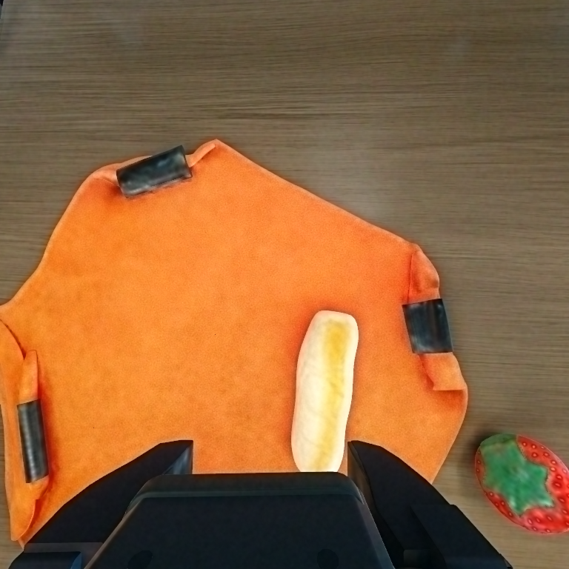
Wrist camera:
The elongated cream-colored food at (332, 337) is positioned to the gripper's right.
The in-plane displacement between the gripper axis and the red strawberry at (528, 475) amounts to 5.0 inches to the right and 1.0 inches down.
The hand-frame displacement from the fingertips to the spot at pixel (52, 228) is 6.5 inches to the left, 4.6 inches up and 3.4 inches forward.
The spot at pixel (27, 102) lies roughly 12.0 inches from the fingertips.
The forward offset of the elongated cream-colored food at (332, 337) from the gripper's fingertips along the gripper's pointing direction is 2.1 inches.
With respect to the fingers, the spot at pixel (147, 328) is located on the left.
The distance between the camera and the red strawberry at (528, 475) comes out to 5.1 inches.
